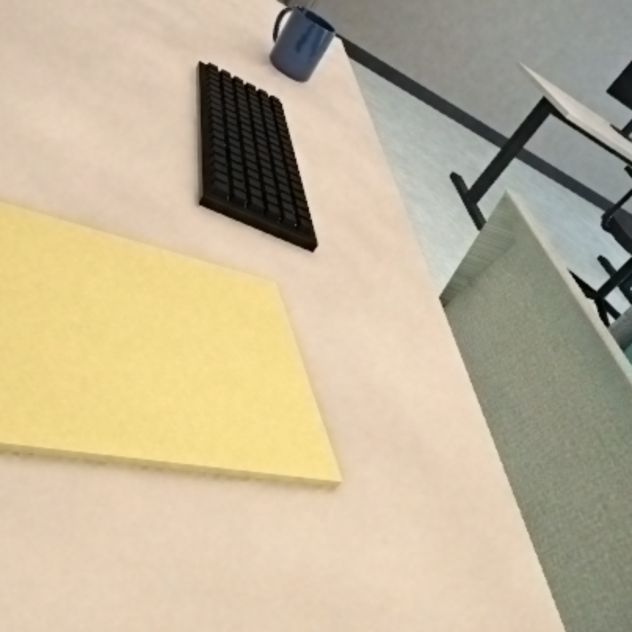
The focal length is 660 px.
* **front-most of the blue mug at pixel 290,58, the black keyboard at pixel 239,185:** The black keyboard
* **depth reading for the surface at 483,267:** 42 inches
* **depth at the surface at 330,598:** 15 inches
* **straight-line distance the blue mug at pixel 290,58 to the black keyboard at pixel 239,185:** 20 inches
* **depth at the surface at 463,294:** 43 inches
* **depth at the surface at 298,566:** 15 inches
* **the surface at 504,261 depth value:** 40 inches
